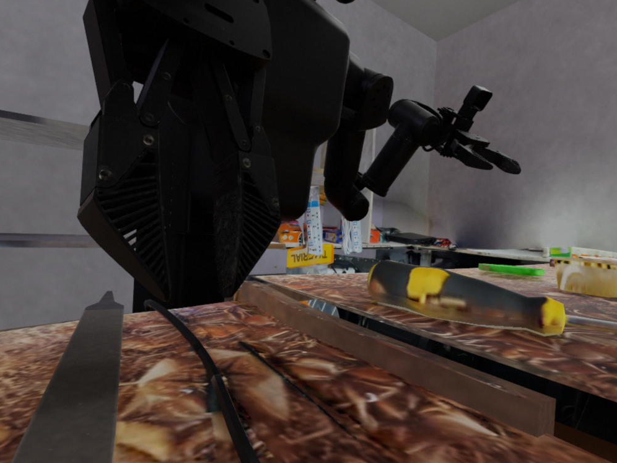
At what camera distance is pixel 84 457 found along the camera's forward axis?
104 mm

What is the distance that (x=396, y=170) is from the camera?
934 millimetres

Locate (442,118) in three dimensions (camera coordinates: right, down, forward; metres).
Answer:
(0.337, -0.283, 0.920)

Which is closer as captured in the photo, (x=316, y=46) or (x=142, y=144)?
(x=142, y=144)

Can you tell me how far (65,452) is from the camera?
0.105 metres

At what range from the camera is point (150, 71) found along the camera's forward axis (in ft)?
0.644

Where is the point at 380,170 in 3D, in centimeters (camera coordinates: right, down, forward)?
(18.4, -15.6, 93.5)

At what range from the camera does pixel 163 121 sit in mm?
706

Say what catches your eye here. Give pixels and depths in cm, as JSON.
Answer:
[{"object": "green round lid", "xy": [536, 272], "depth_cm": 46.4}, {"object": "black cord", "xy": [230, 419], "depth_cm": 12.8}, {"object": "grey flat metal file", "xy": [78, 404], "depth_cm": 13.2}]

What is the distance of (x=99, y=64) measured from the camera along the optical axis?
168mm

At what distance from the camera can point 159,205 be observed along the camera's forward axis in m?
0.157

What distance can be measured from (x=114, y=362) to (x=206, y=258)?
540mm

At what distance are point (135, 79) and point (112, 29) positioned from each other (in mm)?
41

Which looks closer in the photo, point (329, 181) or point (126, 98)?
point (126, 98)

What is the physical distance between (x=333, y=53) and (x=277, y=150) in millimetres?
197

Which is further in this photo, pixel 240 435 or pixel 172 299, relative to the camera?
pixel 172 299

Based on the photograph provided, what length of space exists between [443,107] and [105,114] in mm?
932

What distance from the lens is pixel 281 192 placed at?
595 millimetres
